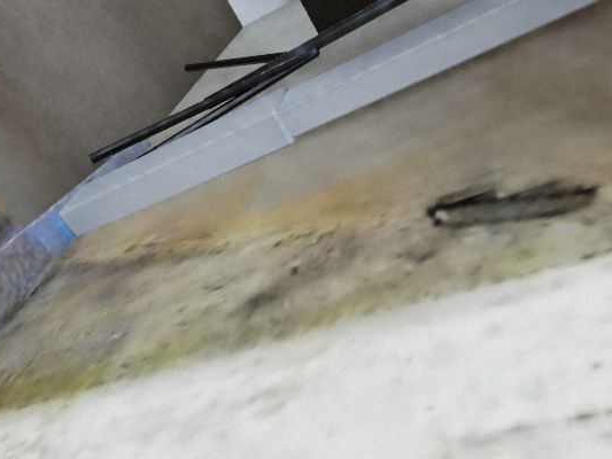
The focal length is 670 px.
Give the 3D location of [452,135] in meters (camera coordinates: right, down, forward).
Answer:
(0.131, -0.083, 0.603)

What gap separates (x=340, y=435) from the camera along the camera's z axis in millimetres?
361

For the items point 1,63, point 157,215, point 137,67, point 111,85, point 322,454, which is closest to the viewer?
point 322,454

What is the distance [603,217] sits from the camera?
1.337 feet

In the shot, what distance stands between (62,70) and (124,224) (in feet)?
1.224

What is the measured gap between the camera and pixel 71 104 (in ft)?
3.542

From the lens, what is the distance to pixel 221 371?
0.470 m

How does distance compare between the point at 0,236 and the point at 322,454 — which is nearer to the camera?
the point at 322,454

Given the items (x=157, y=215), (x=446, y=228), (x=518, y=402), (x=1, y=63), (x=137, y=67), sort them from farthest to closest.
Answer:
(x=137, y=67) > (x=1, y=63) > (x=157, y=215) > (x=446, y=228) > (x=518, y=402)

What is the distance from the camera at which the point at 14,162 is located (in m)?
0.927

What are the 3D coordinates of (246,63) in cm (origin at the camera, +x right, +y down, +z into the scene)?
(-11.2, -31.1, 125.7)

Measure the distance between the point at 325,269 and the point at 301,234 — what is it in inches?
3.04

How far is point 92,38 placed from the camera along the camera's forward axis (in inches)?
46.98

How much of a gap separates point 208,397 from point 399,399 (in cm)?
14.7

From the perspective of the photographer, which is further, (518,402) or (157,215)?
(157,215)

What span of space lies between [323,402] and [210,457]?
0.248 feet

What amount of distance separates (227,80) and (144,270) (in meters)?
0.702

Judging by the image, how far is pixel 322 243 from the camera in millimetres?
554

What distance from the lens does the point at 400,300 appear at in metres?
0.437

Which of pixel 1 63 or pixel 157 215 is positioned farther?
pixel 1 63

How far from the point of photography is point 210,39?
1632 mm

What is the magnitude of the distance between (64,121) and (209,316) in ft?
2.091

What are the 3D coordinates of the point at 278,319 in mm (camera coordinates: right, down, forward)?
(-20, 66, 490)
